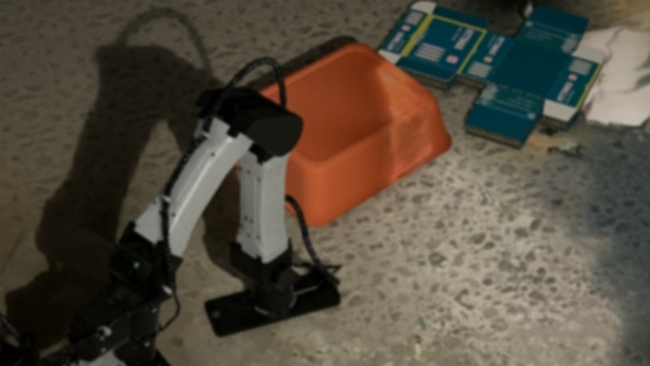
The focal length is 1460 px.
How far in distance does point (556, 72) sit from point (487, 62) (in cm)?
12.5

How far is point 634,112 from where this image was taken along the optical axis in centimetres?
252.9

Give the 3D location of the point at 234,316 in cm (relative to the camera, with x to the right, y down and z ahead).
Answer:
(-13.6, 20.2, 221.5)

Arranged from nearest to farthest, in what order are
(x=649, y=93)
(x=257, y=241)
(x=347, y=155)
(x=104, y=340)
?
(x=104, y=340)
(x=257, y=241)
(x=347, y=155)
(x=649, y=93)

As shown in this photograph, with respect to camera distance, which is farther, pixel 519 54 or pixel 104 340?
pixel 519 54

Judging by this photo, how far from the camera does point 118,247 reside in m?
1.909

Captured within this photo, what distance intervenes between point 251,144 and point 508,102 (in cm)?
73.9

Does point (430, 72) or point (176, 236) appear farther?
point (430, 72)

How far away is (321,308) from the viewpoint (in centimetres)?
223.3

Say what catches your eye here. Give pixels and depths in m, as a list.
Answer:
- flat unfolded blue box [520, 69]: 2.598 m

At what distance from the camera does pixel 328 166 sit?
7.619 feet

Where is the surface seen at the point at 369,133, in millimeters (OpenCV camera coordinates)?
(73, -81, 2375)

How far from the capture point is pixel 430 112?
2424 millimetres

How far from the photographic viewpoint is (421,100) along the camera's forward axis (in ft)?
7.983

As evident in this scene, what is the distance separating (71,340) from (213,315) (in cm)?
33.8

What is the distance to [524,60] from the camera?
2.617m

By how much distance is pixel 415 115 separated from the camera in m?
2.407

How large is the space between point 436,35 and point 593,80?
0.301 m
